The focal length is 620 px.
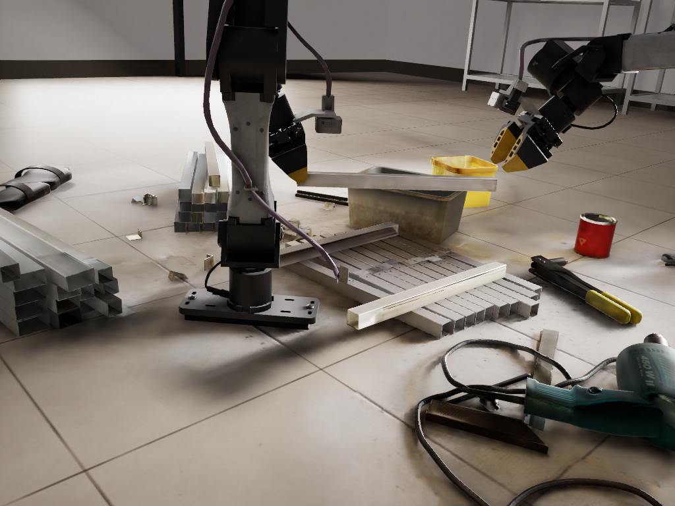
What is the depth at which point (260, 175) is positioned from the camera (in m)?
0.812

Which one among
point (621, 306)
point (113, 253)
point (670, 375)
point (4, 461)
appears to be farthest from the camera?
point (113, 253)

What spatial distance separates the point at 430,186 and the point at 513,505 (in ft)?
2.004

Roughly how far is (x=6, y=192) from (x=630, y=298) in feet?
4.180

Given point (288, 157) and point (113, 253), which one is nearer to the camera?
point (288, 157)

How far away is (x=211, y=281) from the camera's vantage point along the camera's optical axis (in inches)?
40.67

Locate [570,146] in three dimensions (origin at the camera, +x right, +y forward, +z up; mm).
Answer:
(908, 2422, 415)

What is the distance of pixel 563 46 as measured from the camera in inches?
41.55

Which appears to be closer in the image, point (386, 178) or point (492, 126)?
point (386, 178)

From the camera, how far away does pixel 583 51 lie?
0.989 meters

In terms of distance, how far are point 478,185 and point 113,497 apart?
0.764 meters

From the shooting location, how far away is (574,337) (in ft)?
3.019

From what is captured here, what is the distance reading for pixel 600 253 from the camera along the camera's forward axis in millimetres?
1239

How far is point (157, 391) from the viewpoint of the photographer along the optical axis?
0.730m

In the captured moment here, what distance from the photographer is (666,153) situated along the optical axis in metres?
2.391

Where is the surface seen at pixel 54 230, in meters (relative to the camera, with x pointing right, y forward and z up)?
(-0.554, 1.217, 0.043)

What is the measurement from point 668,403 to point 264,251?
53.6 cm
